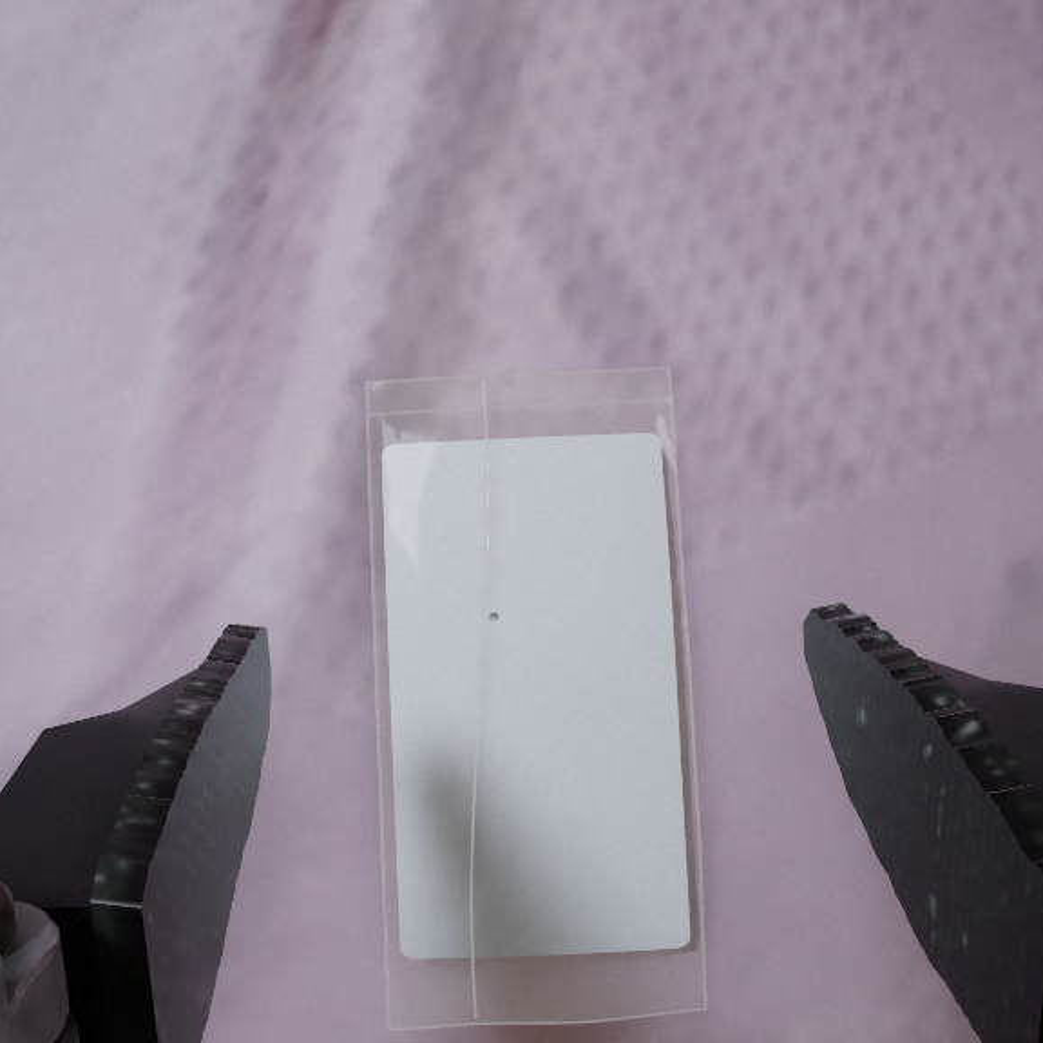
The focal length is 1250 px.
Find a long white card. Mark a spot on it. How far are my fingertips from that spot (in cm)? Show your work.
Where the fingertips would meet: at (530, 656), depth ≈ 13.9 cm
Long white card: at (522, 884), depth ≈ 17.1 cm
Forward = object depth - fingertip depth = 17.1 - 13.9 = 3.2 cm
Right of the fingertips ≈ 0.1 cm
Down from the fingertips ≈ 3.5 cm
Distance = √(forward² + right² + down²) = √(3.2² + 0.1² + 3.5²) = 4.7 cm
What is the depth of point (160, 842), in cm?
8.2
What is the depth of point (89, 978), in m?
0.079
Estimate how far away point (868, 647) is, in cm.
11.1
